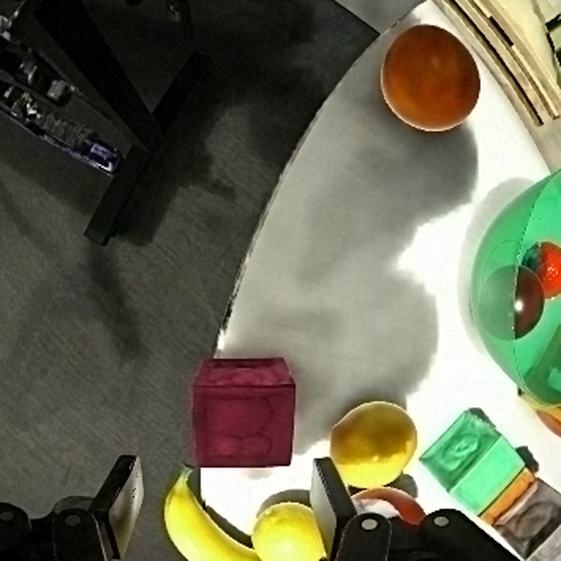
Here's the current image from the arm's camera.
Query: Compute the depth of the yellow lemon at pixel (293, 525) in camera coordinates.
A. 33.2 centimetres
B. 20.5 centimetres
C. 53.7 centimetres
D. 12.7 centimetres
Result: B
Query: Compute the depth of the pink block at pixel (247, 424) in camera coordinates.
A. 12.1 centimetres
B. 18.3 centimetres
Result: B
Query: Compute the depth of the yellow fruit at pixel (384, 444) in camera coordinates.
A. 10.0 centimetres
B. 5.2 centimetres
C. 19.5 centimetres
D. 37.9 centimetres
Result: C
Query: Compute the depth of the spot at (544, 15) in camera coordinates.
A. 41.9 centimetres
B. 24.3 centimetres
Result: B
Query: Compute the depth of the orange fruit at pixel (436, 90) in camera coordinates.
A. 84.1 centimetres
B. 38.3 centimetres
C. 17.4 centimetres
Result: C
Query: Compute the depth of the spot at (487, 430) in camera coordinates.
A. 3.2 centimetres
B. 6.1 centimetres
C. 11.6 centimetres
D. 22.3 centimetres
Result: D
